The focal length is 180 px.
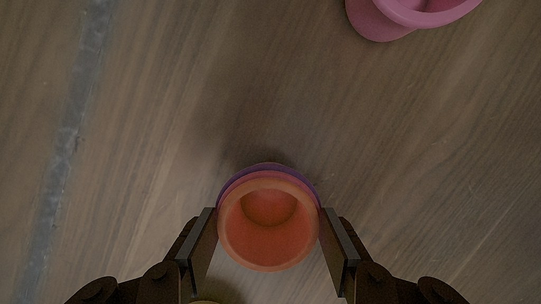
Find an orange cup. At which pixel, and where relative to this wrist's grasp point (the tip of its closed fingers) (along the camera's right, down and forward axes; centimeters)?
(286, 237), offset (1.2, 1.8, 1.6)

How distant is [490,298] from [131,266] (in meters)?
0.347

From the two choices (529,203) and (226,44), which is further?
(529,203)

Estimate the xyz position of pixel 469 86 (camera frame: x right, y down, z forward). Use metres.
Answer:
(0.155, -0.051, 0.139)

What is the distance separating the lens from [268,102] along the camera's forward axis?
0.141m

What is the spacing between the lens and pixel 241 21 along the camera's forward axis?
5.16 inches

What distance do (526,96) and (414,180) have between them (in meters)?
0.104

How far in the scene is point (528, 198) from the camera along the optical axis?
0.156 metres

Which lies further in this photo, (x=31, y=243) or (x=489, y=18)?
(x=31, y=243)

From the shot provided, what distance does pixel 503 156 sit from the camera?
0.489 ft

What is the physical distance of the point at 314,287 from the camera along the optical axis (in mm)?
173

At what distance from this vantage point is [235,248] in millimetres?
106

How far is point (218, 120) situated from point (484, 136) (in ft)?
0.711

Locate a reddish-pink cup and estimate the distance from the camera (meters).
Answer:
(238, 182), 0.103 meters

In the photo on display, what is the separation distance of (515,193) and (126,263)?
35.4 centimetres

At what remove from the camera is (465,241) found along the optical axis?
0.163m

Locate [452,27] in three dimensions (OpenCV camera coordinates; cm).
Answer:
(13.4, -9.2, 13.2)

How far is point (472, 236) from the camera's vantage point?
0.162 m

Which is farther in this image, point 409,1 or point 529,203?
point 529,203
